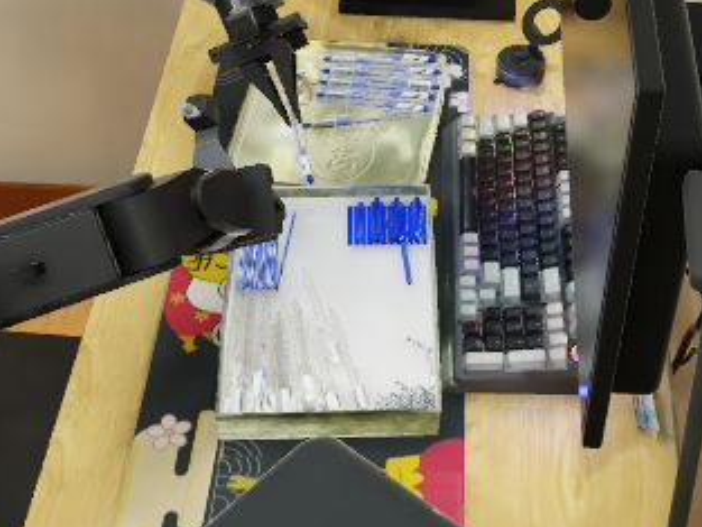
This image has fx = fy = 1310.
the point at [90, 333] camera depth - 1.28 m.
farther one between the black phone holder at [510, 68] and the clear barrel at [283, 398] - The black phone holder.
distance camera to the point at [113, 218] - 1.03 m.
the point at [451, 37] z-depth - 1.62 m.
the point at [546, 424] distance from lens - 1.18 m.
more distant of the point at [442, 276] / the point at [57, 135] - The point at [57, 135].
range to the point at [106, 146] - 2.37 m.
